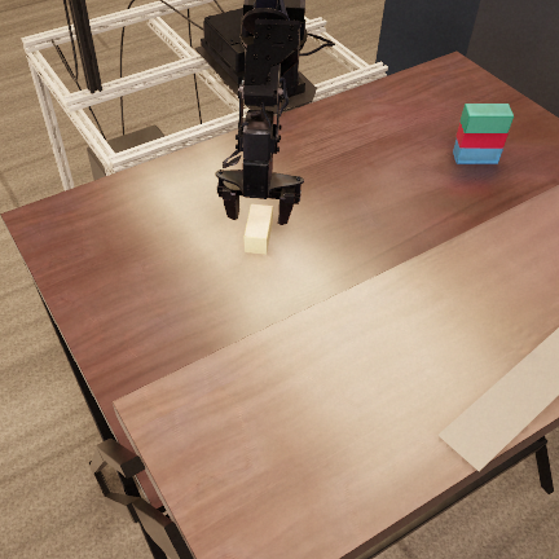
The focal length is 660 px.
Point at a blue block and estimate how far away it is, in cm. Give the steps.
Pixel: (478, 158)
Edges: (453, 151), (499, 160)
Size in pixels = √((499 - 453)² + (160 - 151)²) = 47 px
Real size ≈ 6.5 cm
Distance = focal length · real size / size in pixels = 660 · 6.5 / 47 = 91.3 cm
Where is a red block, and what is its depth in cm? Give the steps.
Pixel: (466, 139)
Edges: (456, 134), (504, 144)
Size in pixels = √((504 - 456)² + (144 - 134)²) = 49 px
Real size ≈ 6.6 cm
Distance = focal length · real size / size in pixels = 660 · 6.6 / 49 = 88.9 cm
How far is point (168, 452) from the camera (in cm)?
51.2
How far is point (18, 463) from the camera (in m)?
1.421
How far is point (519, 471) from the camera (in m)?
1.411
